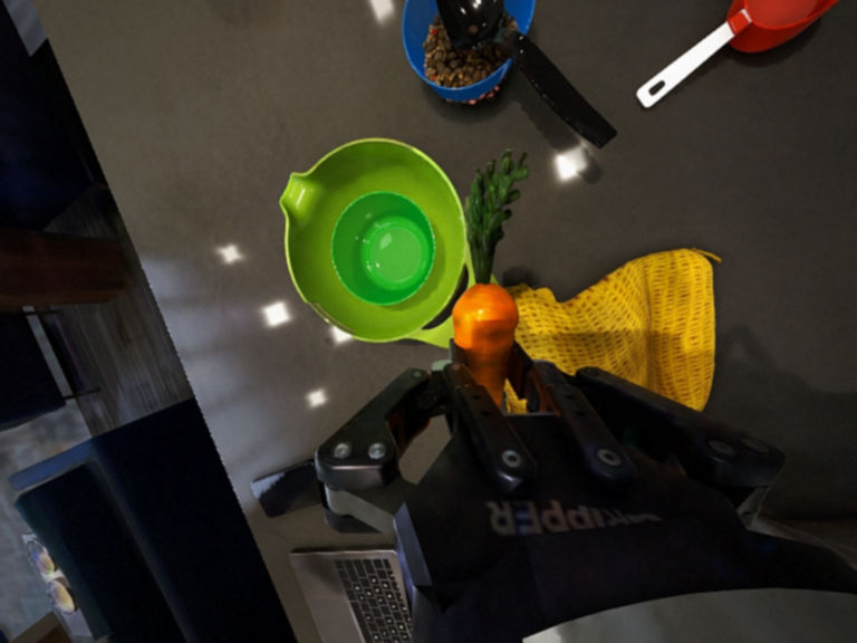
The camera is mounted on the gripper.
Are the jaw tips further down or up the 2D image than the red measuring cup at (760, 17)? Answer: The jaw tips are further down in the 2D image.
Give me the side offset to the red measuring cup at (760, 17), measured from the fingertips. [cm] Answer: To line the gripper up with the red measuring cup at (760, 17), it needs to move 24.5 cm to the right.
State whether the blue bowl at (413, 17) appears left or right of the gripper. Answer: Aligning the TCP with the blue bowl at (413, 17) requires a shift to the left.
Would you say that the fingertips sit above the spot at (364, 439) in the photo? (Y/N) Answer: Y.
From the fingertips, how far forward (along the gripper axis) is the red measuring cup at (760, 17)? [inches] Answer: Along the gripper's pointing direction, the red measuring cup at (760, 17) lies ahead of the fingertips by 5.2 in.
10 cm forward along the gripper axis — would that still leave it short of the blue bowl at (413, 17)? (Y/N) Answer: Y
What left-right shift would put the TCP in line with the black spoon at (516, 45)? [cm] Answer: I need to move sideways to line up with the black spoon at (516, 45), and the move is 4.2 cm to the right.
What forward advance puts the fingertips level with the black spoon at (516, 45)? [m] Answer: For the fingertips to be even with the black spoon at (516, 45), the arm must advance 0.132 m.
